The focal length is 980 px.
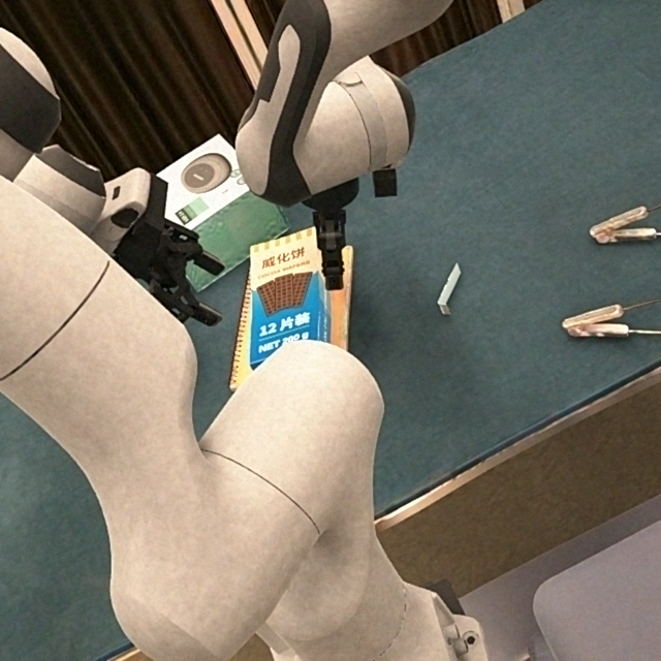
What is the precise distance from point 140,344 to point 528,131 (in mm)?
905

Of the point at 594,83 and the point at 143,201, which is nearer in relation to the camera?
the point at 143,201

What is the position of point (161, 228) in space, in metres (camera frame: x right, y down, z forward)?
(-0.193, -0.116, 1.122)

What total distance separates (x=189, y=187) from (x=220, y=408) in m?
0.350

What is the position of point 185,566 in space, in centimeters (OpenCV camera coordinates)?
(-9.2, 15.0, 62.3)

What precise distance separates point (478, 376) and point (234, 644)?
558 millimetres

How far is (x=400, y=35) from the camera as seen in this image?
2.582 feet

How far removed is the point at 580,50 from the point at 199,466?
106.0cm

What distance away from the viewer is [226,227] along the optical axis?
136.7 cm

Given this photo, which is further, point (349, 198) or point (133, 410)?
point (349, 198)

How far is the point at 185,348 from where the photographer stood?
2.080ft

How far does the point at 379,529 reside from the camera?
3.511 ft

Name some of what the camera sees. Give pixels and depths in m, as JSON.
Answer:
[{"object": "folding wire stand", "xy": [576, 322], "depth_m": 1.100}]

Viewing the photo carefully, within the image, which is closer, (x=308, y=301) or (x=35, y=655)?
(x=35, y=655)

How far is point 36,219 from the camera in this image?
58.8 cm

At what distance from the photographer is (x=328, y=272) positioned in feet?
3.730

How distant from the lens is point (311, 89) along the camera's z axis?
0.823m

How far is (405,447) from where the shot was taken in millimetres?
1101
